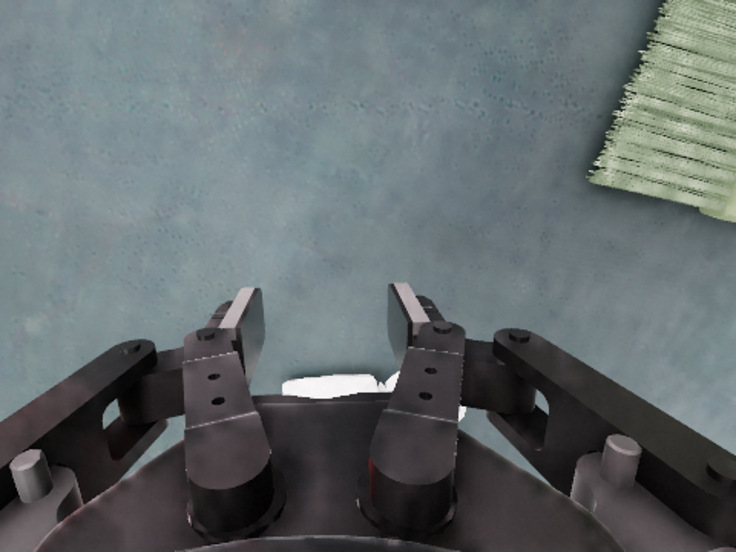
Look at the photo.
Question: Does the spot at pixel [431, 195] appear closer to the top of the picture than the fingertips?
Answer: Yes.

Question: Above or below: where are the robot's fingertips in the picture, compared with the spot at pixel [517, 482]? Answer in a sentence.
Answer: In the picture, the robot's fingertips are above the spot at pixel [517, 482].

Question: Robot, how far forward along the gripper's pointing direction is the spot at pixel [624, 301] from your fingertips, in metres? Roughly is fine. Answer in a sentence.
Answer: Along where the gripper points, the separation between its tips and the spot at pixel [624, 301] is 0.06 metres.

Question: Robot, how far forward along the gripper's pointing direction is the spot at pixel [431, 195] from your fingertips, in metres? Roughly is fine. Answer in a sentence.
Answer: Along where the gripper points, the separation between its tips and the spot at pixel [431, 195] is 0.06 metres.

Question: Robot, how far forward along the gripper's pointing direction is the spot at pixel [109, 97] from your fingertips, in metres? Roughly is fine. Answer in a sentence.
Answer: Along where the gripper points, the separation between its tips and the spot at pixel [109, 97] is 0.06 metres.

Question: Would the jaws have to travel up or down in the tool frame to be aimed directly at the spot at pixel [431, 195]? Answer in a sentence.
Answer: In the end effector's frame, the vertical direction toward the spot at pixel [431, 195] is up.

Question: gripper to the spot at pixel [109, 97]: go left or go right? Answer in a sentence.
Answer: To grasp the spot at pixel [109, 97], the jaws have to slide left.

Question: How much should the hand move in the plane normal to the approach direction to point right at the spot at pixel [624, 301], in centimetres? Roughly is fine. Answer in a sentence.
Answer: To line the gripper up with the spot at pixel [624, 301] in its own frame, it should move 16 centimetres to the right and 2 centimetres down.

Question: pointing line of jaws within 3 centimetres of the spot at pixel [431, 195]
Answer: No.

